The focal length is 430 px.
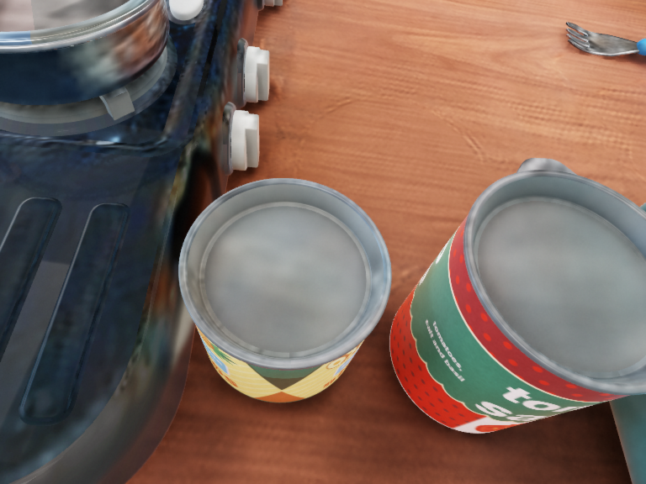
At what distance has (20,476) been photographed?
0.11m

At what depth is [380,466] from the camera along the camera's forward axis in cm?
15.9

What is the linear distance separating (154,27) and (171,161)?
0.05m

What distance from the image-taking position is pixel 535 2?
339 millimetres

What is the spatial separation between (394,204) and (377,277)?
89 mm

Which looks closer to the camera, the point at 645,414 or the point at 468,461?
the point at 645,414

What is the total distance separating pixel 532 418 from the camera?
135 millimetres

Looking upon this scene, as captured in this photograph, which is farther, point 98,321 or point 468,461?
point 468,461

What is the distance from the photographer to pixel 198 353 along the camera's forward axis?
0.563 ft

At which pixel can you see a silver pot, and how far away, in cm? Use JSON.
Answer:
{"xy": [126, 47], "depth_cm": 15.5}

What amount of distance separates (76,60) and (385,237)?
0.14m

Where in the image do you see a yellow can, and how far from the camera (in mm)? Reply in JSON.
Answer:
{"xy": [281, 324], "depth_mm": 131}

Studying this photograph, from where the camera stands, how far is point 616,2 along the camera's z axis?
13.93 inches

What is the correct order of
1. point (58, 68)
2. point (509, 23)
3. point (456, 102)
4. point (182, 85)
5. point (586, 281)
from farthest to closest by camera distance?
point (509, 23) > point (456, 102) > point (182, 85) > point (58, 68) > point (586, 281)

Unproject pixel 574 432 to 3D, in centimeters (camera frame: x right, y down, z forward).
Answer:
(10.2, 7.7, 17.3)

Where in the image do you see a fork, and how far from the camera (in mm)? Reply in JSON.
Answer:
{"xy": [613, 46], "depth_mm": 312}

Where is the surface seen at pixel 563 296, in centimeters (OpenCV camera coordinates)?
(6.6, 1.5, 11.7)

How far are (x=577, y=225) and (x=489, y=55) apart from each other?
211mm

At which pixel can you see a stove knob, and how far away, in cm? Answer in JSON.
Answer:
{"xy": [239, 143], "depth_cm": 19.5}

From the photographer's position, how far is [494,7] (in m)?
0.33

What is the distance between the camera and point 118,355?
4.99 inches
